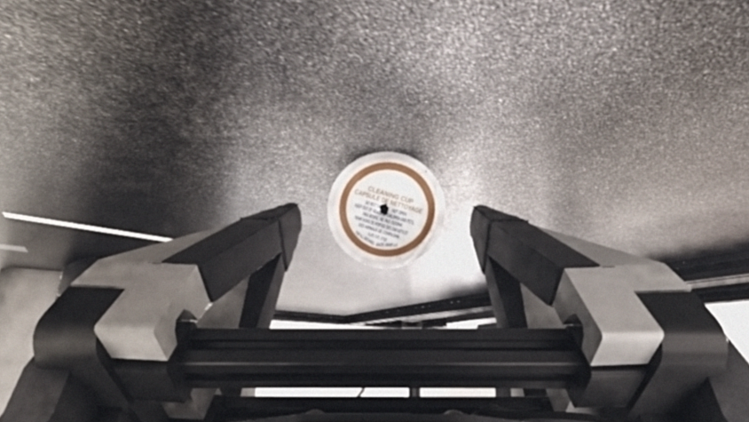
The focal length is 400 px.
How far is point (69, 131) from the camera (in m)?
0.164
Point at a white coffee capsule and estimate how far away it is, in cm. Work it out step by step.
Position in the image: (391, 221)
Opposite edges: (327, 210), (445, 210)
Apparent size = 445 - 327 = 118 px
Physical size ~ 5.1 cm
Depth = focal length * physical size / apparent size = 400 * 5.1 / 118 = 17.3 cm
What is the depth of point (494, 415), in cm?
7.5
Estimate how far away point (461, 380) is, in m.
0.090
